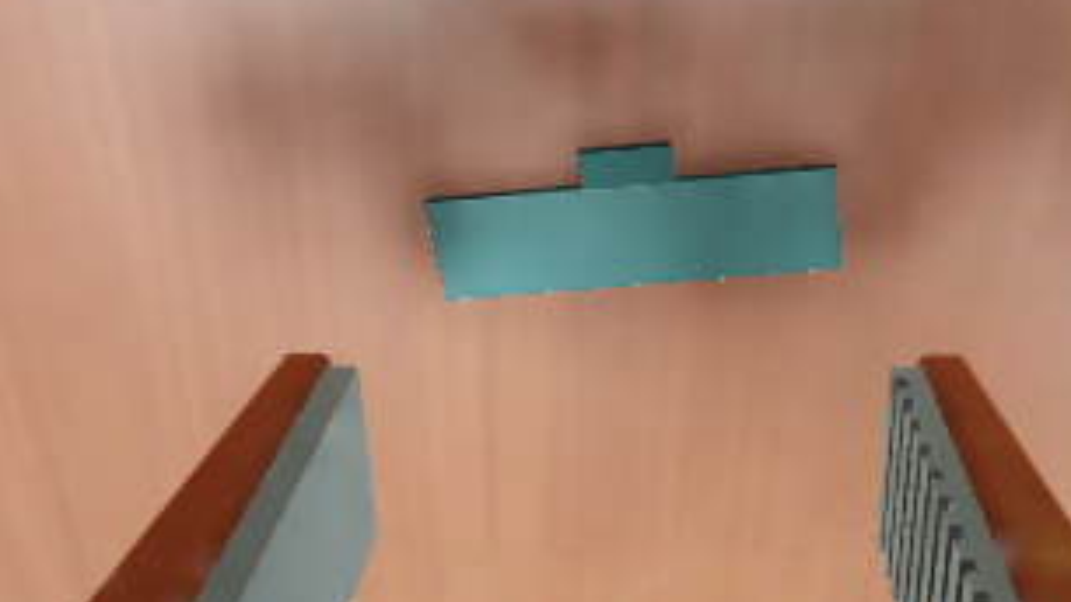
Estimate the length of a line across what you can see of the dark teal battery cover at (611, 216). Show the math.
Actual size ≈ 5.3 cm
Edges: (431, 231), (835, 198)
Size in pixels = √((835 − 431)² + (231 − 198)²) = 405 px
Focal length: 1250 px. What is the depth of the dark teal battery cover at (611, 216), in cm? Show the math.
Depth = focal length × actual size ÷ size in pixels = 1250 × 5.3 ÷ 405 = 16.4 cm
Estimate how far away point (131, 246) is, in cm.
16.8
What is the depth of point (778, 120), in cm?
15.8
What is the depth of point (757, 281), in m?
0.171
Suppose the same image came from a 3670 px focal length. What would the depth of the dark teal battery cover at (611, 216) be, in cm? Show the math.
Depth = focal length × actual size ÷ size in pixels = 3670 × 5.3 ÷ 405 = 48.0 cm
